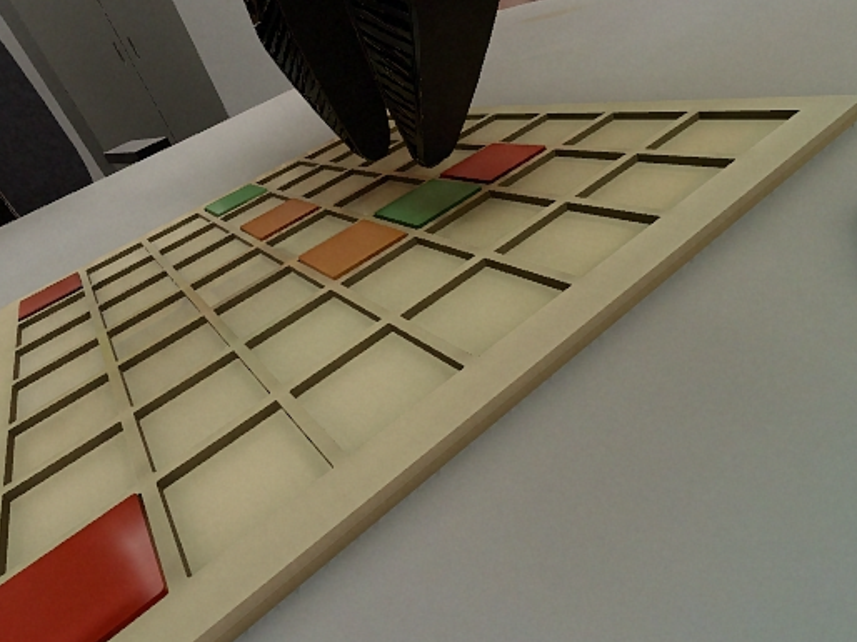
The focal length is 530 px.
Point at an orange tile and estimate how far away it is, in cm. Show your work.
Position in the image: (355, 247)
Endpoints: (314, 270), (386, 226)
Size in pixels = sqrt((386 - 314)^2 + (270 - 226)^2) = 84 px
Physical size: about 2.5 cm
Depth = focal length * physical size / size in pixels = 530 * 2.5 / 84 = 15.8 cm
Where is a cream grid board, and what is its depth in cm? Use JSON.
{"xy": [245, 484], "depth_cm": 9.3}
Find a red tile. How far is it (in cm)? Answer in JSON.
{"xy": [60, 616], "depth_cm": 7.8}
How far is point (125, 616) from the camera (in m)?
0.074
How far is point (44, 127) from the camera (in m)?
1.214
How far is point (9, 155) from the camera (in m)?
1.181
